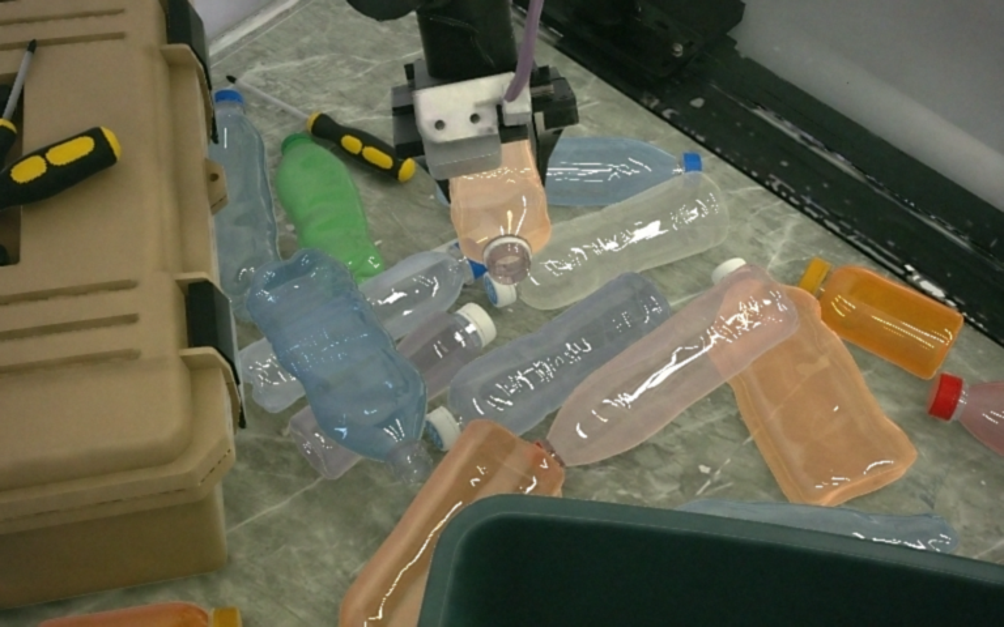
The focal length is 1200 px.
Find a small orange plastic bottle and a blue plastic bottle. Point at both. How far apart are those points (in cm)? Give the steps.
Small orange plastic bottle: pixel (922, 320), depth ≈ 91.5 cm
Blue plastic bottle: pixel (331, 325), depth ≈ 86.5 cm
Gap in the image plane ≈ 44.3 cm
Depth gap = 91.5 - 86.5 = 5.0 cm
Total distance = sqrt(gap in the image plane^2 + depth gap^2) = sqrt(44.3^2 + 5.0^2) = 44.6 cm
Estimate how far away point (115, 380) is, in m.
0.69
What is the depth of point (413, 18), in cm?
116.6
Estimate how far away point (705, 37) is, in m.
1.13
